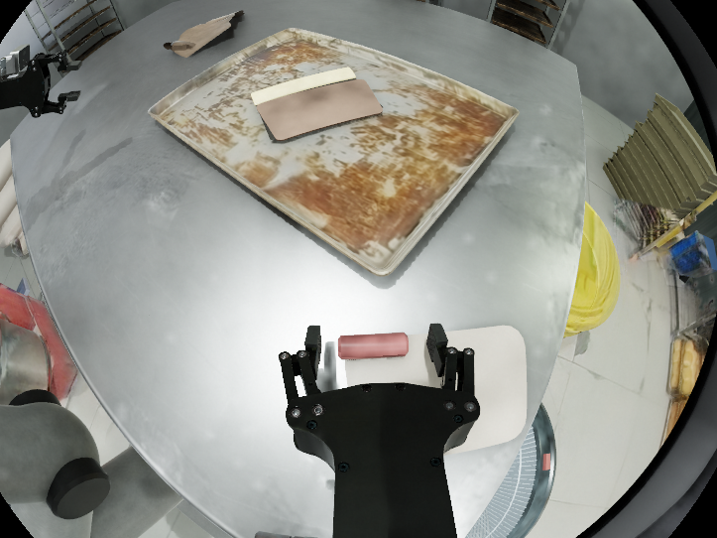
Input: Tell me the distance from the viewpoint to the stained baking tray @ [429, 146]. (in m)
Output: 0.296 metres
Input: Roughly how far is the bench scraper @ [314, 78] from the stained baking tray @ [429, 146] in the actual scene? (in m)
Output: 0.194 metres
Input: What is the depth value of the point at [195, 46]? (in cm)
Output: 43.7 centimetres
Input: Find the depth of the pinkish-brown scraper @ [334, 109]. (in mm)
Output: 315 millimetres
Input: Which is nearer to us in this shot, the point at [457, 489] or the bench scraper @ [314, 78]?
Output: The point at [457, 489]
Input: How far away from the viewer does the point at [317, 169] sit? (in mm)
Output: 283 millimetres
